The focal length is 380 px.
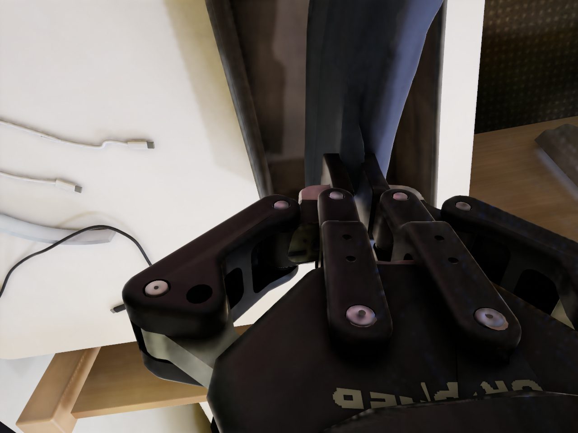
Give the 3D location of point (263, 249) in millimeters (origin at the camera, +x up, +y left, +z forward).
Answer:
(-11, 8, 127)

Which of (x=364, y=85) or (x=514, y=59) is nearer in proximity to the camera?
(x=364, y=85)

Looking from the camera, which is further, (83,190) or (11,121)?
(83,190)

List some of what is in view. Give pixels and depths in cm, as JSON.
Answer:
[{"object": "white cable", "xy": [134, 145], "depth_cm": 40.9}, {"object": "black cable", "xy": [104, 227], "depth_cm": 44.4}]

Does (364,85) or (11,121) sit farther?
(11,121)

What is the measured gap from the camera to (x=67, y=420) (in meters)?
0.599

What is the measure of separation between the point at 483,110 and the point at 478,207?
1.434 metres

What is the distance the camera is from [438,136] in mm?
281

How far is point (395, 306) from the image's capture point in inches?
3.37

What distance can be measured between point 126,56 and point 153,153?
101mm

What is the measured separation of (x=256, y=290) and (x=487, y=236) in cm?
7.1

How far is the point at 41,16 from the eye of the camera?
1.138 feet

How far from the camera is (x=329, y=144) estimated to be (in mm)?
195

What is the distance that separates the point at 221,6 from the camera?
277 mm

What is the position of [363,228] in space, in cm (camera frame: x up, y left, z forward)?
(-0.3, -2.0, 10.1)

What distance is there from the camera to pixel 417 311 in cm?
8.5

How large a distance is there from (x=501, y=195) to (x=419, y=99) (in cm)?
65.7

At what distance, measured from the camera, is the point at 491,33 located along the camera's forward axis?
1.219m
